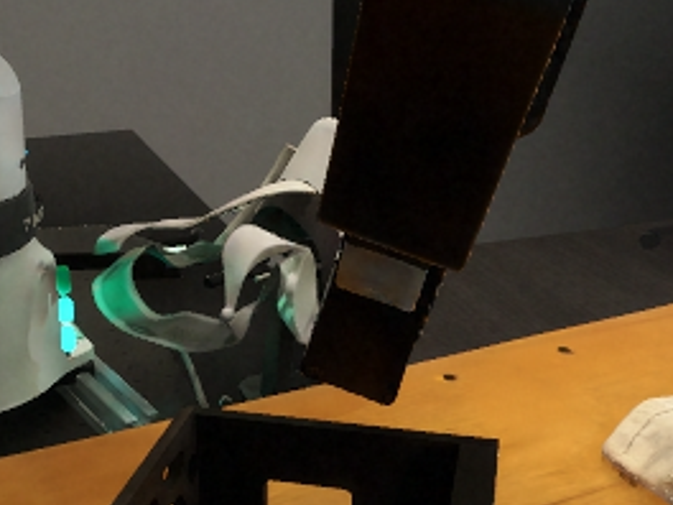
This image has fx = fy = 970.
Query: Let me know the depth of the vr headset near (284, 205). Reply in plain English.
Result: 714 millimeters.
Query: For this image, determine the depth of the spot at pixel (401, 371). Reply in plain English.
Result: It's roughly 201 millimeters from the lens.
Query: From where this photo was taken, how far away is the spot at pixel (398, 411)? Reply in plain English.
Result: I'd say 513 millimeters.
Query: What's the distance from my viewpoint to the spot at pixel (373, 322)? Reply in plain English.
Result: Close to 198 millimeters.
